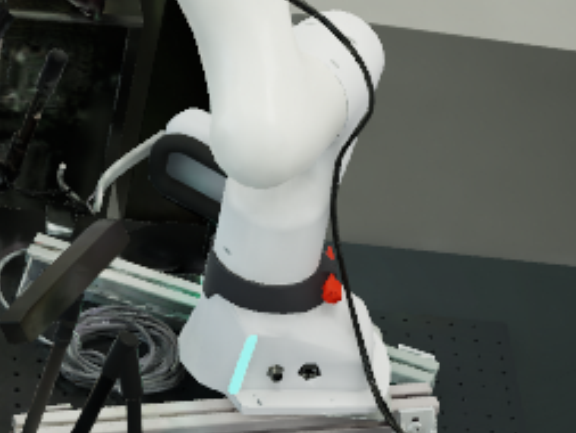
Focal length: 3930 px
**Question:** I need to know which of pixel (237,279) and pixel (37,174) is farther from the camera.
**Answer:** Pixel (37,174)

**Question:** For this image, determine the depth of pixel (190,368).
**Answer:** 4.09 m

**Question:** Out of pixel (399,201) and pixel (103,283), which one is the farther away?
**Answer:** Pixel (399,201)

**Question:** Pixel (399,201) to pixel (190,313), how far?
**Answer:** 0.73 m

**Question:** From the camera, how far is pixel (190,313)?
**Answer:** 4.20 m

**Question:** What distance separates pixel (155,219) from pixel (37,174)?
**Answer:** 0.28 m

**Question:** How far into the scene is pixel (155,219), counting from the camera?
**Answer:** 5.53 m

